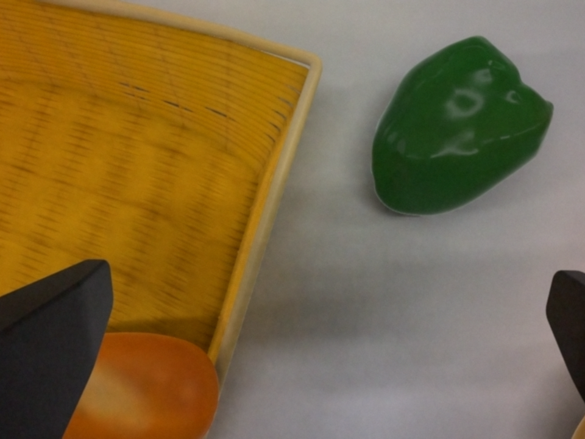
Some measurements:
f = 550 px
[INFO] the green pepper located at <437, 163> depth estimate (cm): 27.0
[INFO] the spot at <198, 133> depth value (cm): 36.2
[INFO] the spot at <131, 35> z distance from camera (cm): 31.6
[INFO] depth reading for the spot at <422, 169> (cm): 27.4
